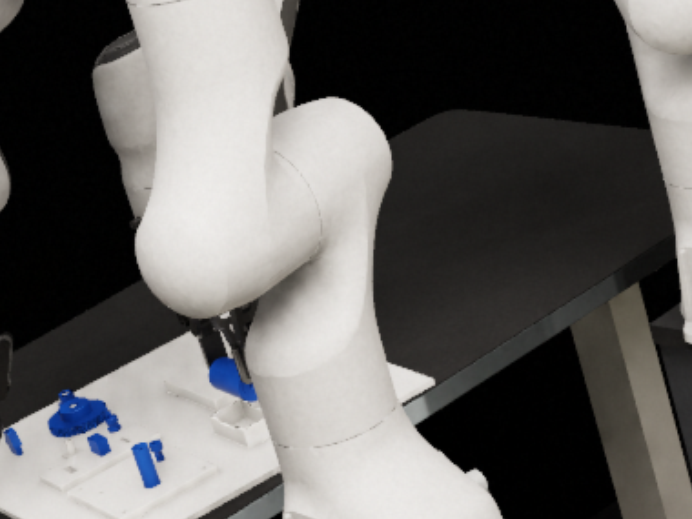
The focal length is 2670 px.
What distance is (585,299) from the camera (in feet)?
8.827

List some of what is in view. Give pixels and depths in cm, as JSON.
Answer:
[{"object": "large blue gear", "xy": [66, 427], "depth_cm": 269.7}]

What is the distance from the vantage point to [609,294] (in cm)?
271.0

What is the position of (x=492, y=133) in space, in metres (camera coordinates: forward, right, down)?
(3.193, 0.175, -0.150)

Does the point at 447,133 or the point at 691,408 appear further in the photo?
the point at 447,133

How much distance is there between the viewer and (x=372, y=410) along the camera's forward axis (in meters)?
2.158

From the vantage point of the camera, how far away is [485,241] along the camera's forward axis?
9.463 ft

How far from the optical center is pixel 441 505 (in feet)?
7.043

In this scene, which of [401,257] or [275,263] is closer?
[275,263]

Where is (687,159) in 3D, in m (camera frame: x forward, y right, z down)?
(2.428, 0.309, -0.091)

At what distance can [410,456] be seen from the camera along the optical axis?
85.60 inches

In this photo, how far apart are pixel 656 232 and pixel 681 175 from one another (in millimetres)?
336

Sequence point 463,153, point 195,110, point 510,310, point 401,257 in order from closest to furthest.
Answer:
point 195,110 < point 510,310 < point 401,257 < point 463,153

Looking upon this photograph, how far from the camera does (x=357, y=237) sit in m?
2.142

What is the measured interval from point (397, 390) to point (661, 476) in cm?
68.2

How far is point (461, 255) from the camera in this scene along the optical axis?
286.5 cm

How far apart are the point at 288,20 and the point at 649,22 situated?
1.021 ft

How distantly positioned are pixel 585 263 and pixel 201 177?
2.605 ft
